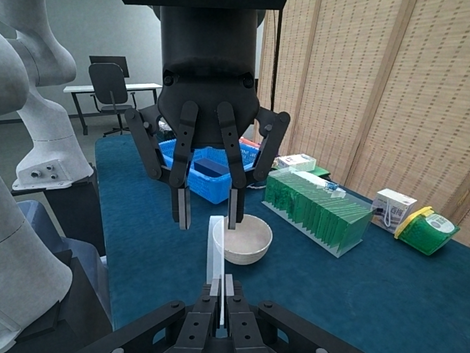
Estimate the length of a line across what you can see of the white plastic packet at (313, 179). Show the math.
Real size ≈ 14.1 cm
Edges: (292, 171), (345, 192)
Apparent size = √((345 − 292)² + (192 − 171)²) = 57 px
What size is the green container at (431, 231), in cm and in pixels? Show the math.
Real size ≈ 9.0 cm
Edges: (415, 248), (439, 214)
Apparent size = √((439 − 415)² + (248 − 214)²) = 42 px
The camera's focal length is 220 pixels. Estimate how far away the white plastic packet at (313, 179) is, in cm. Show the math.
Depth = focal length × real size / apparent size = 220 × 14.1 / 57 = 54.4 cm
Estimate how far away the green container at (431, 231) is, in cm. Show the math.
Depth = focal length × real size / apparent size = 220 × 9.0 / 42 = 47.1 cm
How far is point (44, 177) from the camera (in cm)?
67.6
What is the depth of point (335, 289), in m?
0.385
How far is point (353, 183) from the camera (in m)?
1.260
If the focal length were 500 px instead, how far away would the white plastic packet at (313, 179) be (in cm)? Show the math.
Depth = focal length × real size / apparent size = 500 × 14.1 / 57 = 123.7 cm
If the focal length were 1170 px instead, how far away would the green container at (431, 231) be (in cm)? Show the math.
Depth = focal length × real size / apparent size = 1170 × 9.0 / 42 = 250.7 cm
